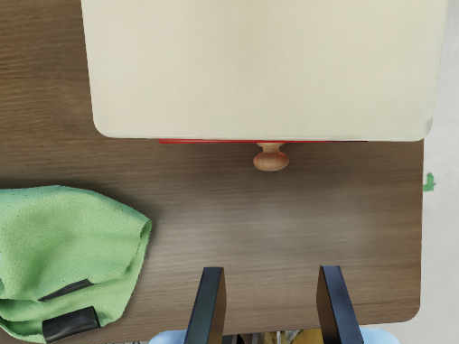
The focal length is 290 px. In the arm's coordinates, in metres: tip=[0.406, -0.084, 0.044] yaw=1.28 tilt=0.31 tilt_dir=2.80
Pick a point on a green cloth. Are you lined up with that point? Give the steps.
Green cloth: at (50, 277)
Where the gripper would land: (267, 210)
Offset right in the picture ≈ -0.183 m
Offset up in the picture ≈ -0.056 m
Picture right, in the arm's axes = (cos(yaw), sin(yaw)) = (cos(1.28), sin(1.28)) = (0.287, 0.958)
Picture up, in the arm's axes = (-sin(yaw), cos(yaw)) = (-0.958, 0.287)
Move = offset right × picture right + offset up × picture up = -0.183 × (0.287, 0.958) + (-0.056) × (-0.958, 0.287) = (0.001, -0.191) m
Target = tip + move = (0.406, -0.084) + (0.001, -0.191) = (0.407, -0.275) m
Distance to move = √(0.001² + (-0.191)²) = 0.191 m
Lined up (within 0.02 m)? 0.191 ≥ 0.02, so no
